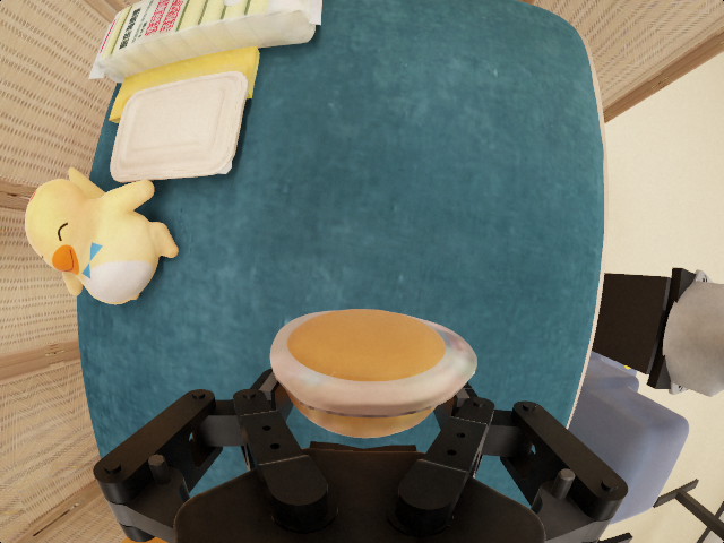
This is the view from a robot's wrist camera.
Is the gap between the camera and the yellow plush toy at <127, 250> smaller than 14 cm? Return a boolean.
false
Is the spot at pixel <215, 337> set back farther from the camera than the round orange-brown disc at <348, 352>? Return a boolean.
true
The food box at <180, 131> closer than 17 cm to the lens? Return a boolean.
false
